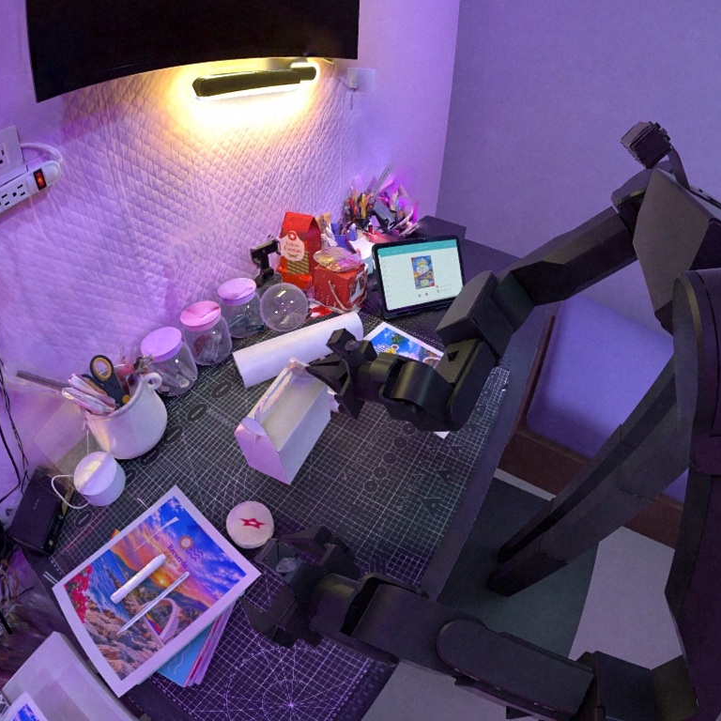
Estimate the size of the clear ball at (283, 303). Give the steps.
Real span ≈ 11.5 cm
Edge pixels: (283, 282), (283, 331)
Apparent span = 331 - 282 = 49 px
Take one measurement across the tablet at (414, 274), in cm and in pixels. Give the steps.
Real span ≈ 18.9 cm
Edge pixels: (409, 239), (419, 310)
Apparent span = √((419 - 409)² + (310 - 239)²) = 72 px
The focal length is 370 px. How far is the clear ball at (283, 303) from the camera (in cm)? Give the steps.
Distance from the camera = focal length · real span / apparent span = 370 · 11.5 / 49 = 86.8 cm
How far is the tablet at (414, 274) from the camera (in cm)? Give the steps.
Distance from the camera = focal length · real span / apparent span = 370 · 18.9 / 72 = 97.1 cm
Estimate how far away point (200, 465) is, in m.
0.622
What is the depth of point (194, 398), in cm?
73.4
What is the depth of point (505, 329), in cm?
58.8
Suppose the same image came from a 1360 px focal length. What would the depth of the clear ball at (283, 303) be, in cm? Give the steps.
Distance from the camera = focal length · real span / apparent span = 1360 · 11.5 / 49 = 319.2 cm
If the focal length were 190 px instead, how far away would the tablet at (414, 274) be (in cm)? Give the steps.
Distance from the camera = focal length · real span / apparent span = 190 · 18.9 / 72 = 49.9 cm
